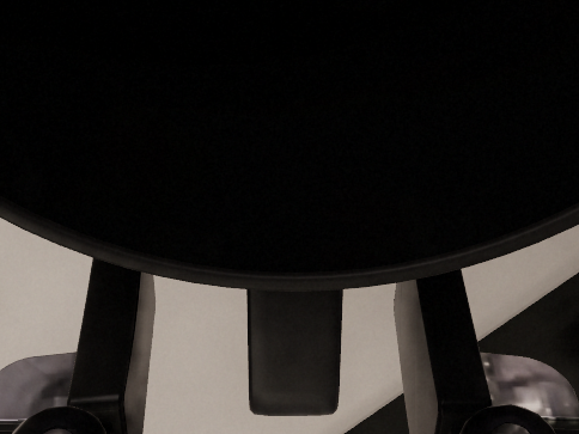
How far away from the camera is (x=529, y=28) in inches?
5.85

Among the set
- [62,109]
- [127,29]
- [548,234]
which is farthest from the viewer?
[127,29]

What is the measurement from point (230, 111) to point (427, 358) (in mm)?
51

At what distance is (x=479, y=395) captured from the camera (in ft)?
0.395

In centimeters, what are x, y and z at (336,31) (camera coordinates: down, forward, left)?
(-3.4, 17.7, -0.9)

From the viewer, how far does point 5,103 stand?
0.405 feet

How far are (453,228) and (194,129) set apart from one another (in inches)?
1.80

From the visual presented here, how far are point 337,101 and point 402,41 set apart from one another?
23 millimetres

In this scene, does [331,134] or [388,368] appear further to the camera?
[388,368]

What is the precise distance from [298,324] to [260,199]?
0.018m

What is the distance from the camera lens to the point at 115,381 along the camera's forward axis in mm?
120

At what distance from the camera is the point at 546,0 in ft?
0.495

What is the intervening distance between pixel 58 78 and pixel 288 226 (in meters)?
0.042

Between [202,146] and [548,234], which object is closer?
[548,234]

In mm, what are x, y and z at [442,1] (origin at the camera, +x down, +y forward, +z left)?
(-39, 173, -27)

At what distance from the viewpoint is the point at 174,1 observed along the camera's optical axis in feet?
0.577

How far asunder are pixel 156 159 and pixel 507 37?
0.060 meters

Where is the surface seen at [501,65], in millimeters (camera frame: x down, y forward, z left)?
(-23, 146, -32)

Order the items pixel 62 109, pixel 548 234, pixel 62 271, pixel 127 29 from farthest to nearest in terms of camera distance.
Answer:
pixel 62 271 > pixel 127 29 > pixel 62 109 > pixel 548 234

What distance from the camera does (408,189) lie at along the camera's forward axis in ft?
0.419

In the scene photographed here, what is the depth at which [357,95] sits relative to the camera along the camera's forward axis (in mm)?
157

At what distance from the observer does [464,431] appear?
115 millimetres
